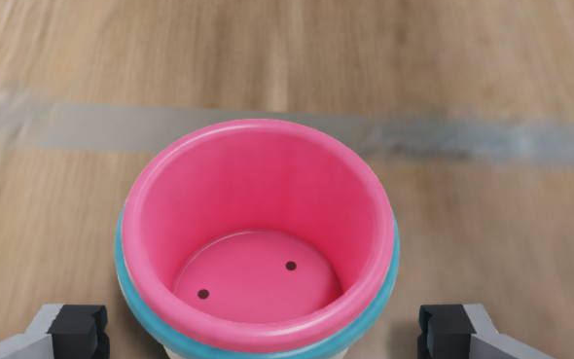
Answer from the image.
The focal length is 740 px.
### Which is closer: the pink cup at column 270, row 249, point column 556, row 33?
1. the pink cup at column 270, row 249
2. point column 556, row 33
1

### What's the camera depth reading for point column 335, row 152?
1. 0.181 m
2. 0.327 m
1

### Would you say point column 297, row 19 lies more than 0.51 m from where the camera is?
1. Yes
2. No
2

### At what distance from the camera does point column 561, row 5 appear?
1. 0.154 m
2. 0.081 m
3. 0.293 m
3

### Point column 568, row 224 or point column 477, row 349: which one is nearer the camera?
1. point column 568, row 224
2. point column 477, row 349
2

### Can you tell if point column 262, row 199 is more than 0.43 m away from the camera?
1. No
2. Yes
1

